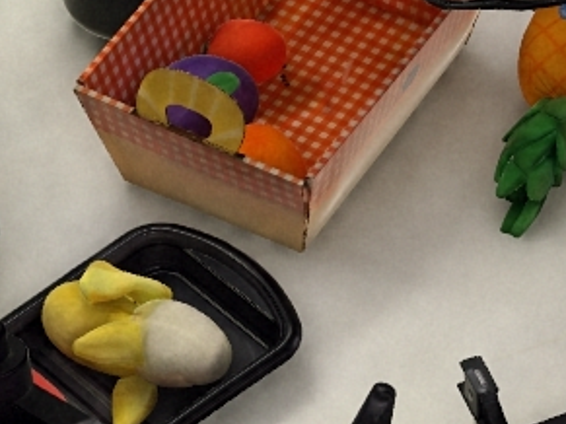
How far is the toy fruit at (100, 308) to point (401, 251)? Roughly is fine. Use a full sentence.
Between the toy fruit at (100, 308) and point (401, 251), the distance is 0.2 meters.
Tell me the distance from the camera to point (401, 251). Roughly is fine. Use a full sentence.
In this image, the depth of point (401, 251) is roughly 2.8 meters.
Is the toy fruit at (100, 308) less than 6 meters away from where the picture was taken?
yep
What distance is point (485, 273) from the camera at? Roughly is fine. Use a full sentence.
The range from the camera to point (485, 273) is 2.8 meters.
Estimate how far from the lens point (442, 133) is. Roughly is fine. Use a full sentence.
Judging by eye, point (442, 133) is 2.9 meters from the camera.
What's the z-distance of point (384, 423) from the camera? Roughly is fine. Use a full sentence.
The distance between the lens and point (384, 423) is 2.6 meters.
What's the depth to point (325, 405)? Roughly is fine. Use a full sentence.
From where the picture was taken, point (325, 405) is about 2.7 meters away.
How far are point (405, 261) and point (442, 133) from each other? Roughly is fine. Use a full sentence.
The distance separating point (405, 261) and point (442, 133) is roughly 0.1 meters.
